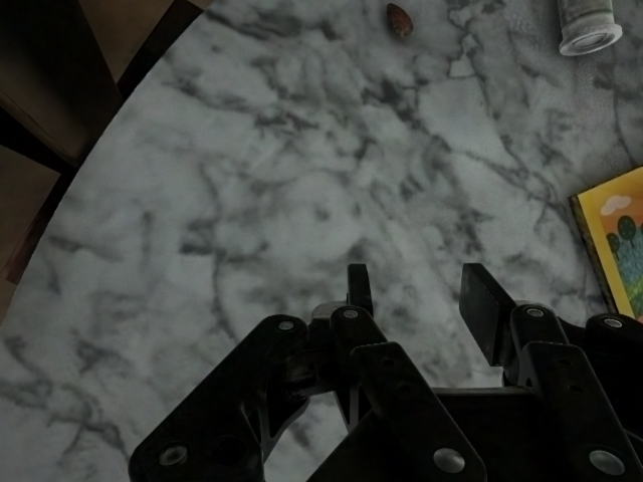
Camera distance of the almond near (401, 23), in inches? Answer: I'd estimate 10.1 inches.
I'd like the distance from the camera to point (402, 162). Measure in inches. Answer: Roughly 10.3 inches from the viewpoint.
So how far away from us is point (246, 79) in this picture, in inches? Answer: Somewhere near 9.4 inches.
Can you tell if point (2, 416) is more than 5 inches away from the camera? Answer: yes
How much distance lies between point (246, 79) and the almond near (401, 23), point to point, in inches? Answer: Straight line: 3.9 inches.
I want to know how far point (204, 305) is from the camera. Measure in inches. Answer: I'd estimate 9.0 inches.
